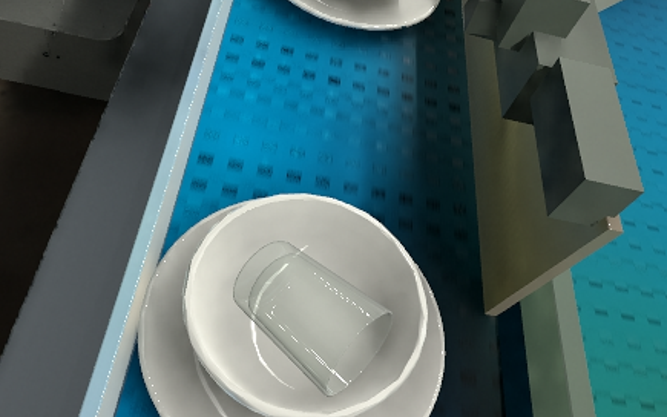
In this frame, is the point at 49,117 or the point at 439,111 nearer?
the point at 439,111

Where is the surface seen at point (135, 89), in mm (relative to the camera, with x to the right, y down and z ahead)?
(-122, -73, 354)

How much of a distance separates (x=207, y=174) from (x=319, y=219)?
92 mm

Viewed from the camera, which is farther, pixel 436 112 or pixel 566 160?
pixel 436 112

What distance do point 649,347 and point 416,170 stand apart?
0.185 metres

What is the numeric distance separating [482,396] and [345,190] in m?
0.149

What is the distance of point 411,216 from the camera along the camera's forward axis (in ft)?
1.223

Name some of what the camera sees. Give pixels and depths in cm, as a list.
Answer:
- small drinking glass (304, 327): 25.0 cm

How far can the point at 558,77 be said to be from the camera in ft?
0.878

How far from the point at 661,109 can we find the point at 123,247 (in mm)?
454

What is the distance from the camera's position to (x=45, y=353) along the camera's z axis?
0.258m

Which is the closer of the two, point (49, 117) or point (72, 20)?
point (72, 20)

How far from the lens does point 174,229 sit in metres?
0.330

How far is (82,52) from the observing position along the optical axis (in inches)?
49.79

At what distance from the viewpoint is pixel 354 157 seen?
390 millimetres

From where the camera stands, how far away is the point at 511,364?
1.215 feet

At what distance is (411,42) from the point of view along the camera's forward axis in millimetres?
471

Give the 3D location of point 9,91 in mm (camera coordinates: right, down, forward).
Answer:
(-786, -285, 1399)
